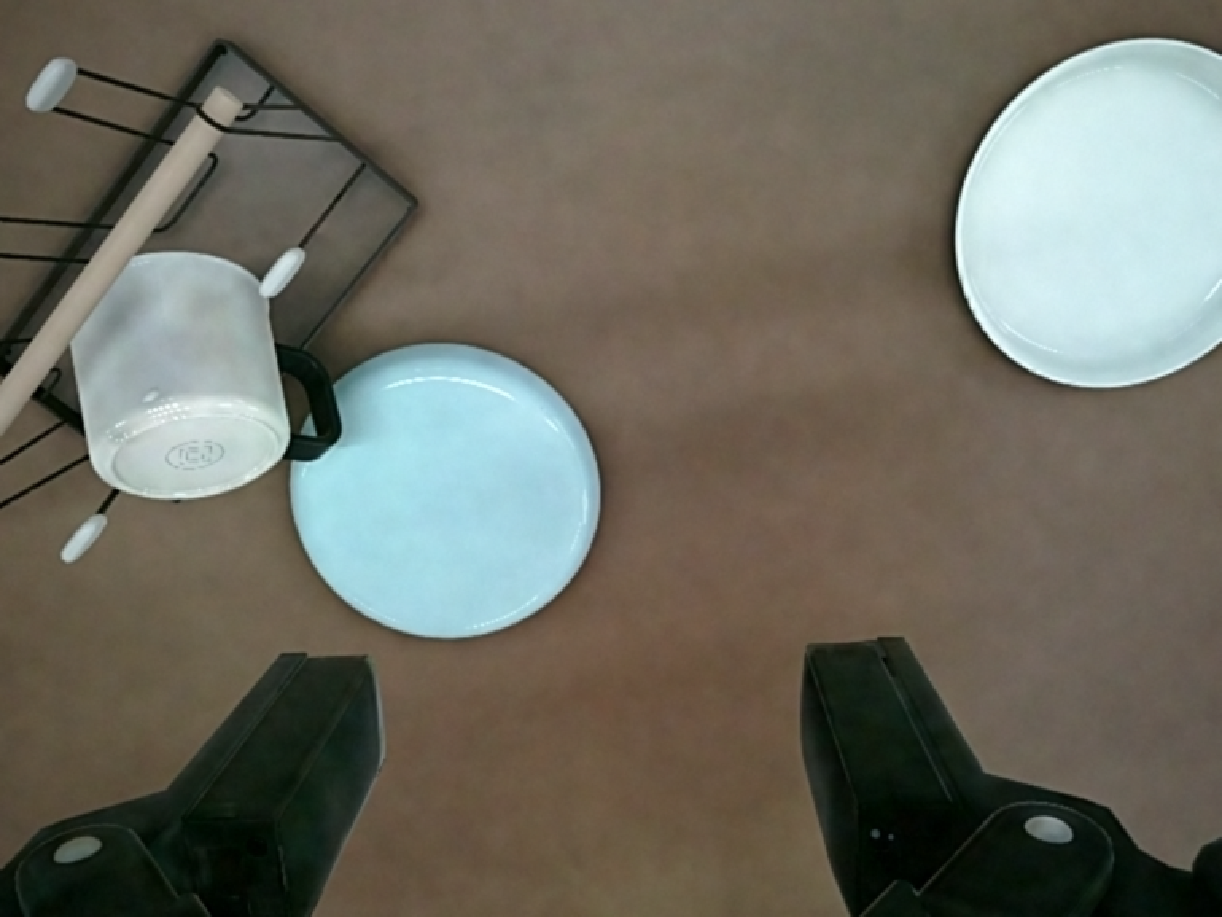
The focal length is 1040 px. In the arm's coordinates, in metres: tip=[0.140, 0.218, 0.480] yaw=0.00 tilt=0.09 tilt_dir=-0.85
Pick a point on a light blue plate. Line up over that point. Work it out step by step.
Light blue plate: at (396, 508)
Going straight down, the gripper lands at: (586, 297)
Gap right in the image ≈ -0.116 m
Gap up in the image ≈ -0.113 m
Image right, in the arm's axes = (cos(yaw), sin(yaw)) = (cos(0.00), sin(0.00)) = (1.000, 0.000)
Image up, in the arm's axes = (-sin(yaw), cos(yaw)) = (0.000, 1.000)
Move = gap right · image right + gap up · image up = -0.116 · (1.000, 0.000) + (-0.113) · (0.000, 1.000) = (-0.116, -0.113) m
Goal = tip + move = (0.140, 0.218) + (-0.116, -0.113) = (0.024, 0.105) m
Distance to move = √((-0.116)² + (-0.113)²) = 0.162 m
Lined up to begin with (within 0.02 m)? 0.162 ≥ 0.02, so no
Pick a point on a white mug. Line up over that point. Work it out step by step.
White mug: at (188, 308)
Going straight down, the gripper lands at: (586, 297)
Gap right in the image ≈ -0.174 m
Gap up in the image ≈ 0.024 m
Image right, in the arm's axes = (cos(yaw), sin(yaw)) = (cos(0.00), sin(0.00)) = (1.000, 0.000)
Image up, in the arm's axes = (-sin(yaw), cos(yaw)) = (0.000, 1.000)
Move = gap right · image right + gap up · image up = -0.174 · (1.000, 0.000) + 0.024 · (0.000, 1.000) = (-0.174, 0.024) m
Goal = tip + move = (0.140, 0.218) + (-0.174, 0.024) = (-0.034, 0.242) m
Distance to move = √((-0.174)² + 0.024²) = 0.176 m
Lined up to begin with (within 0.02 m)? 0.176 ≥ 0.02, so no
